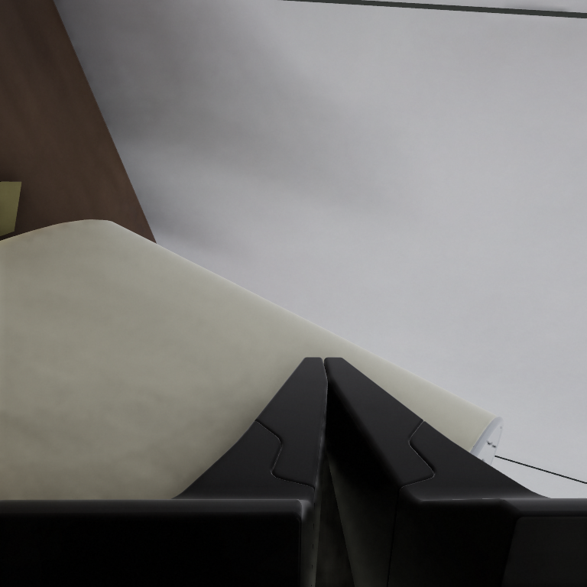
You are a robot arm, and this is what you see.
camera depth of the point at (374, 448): 67 mm
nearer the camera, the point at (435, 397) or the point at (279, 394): the point at (279, 394)
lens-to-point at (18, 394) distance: 109 mm
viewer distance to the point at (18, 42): 217 mm
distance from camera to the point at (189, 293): 157 mm
